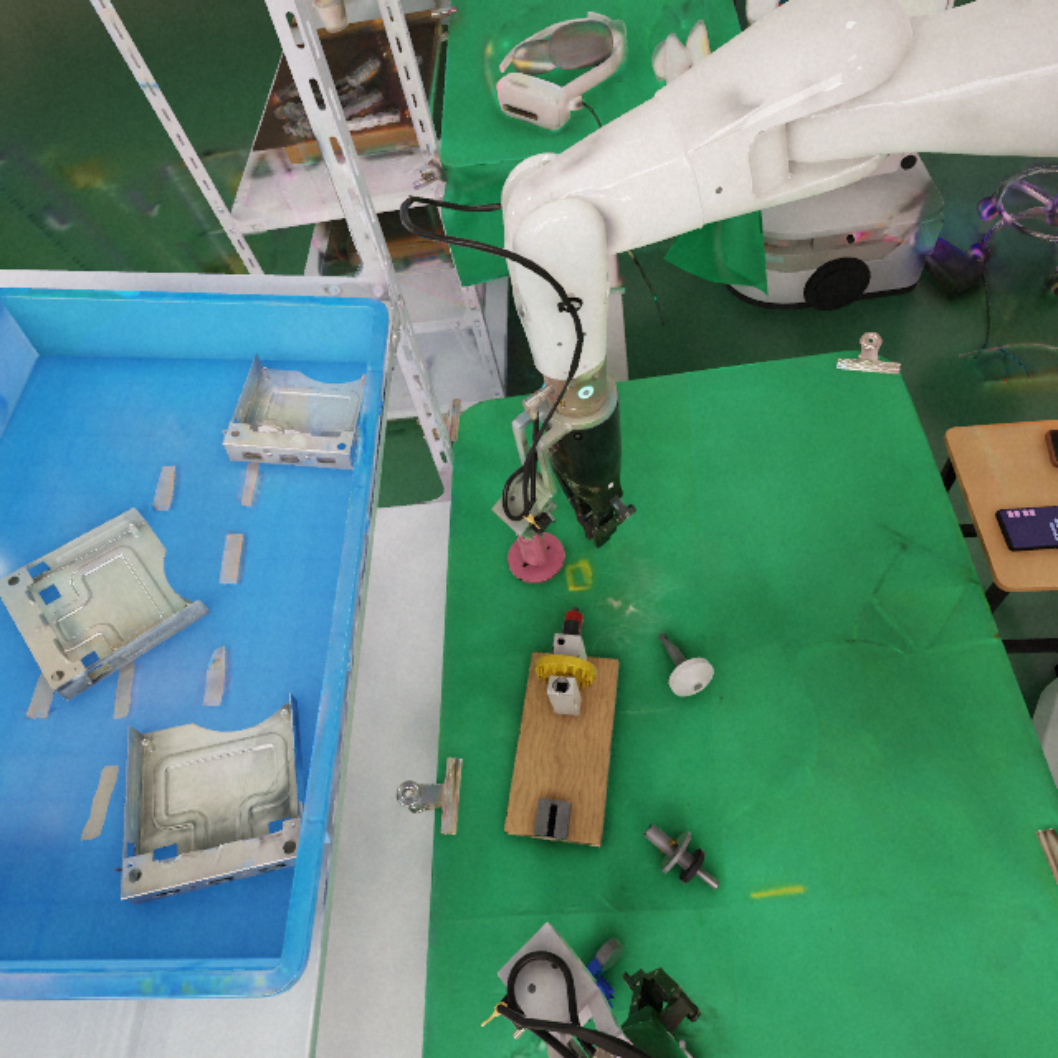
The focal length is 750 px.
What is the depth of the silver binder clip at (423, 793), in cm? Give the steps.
Physical size ≈ 6.5 cm
Edges: (396, 791), (459, 796)
Size in pixels = √((459 − 396)² + (796 − 791)²) = 63 px
Depth = focal length × physical size ÷ size in pixels = 750 × 6.5 ÷ 63 = 77.4 cm
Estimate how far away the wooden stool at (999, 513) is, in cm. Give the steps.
Physical size ≈ 33.0 cm
Edges: (999, 423), (999, 604)
Size in pixels = 604 − 423 = 181 px
Depth = focal length × physical size ÷ size in pixels = 750 × 33.0 ÷ 181 = 136.7 cm
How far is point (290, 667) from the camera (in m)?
0.574
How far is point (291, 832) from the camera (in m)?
0.488
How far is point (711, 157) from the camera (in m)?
0.462
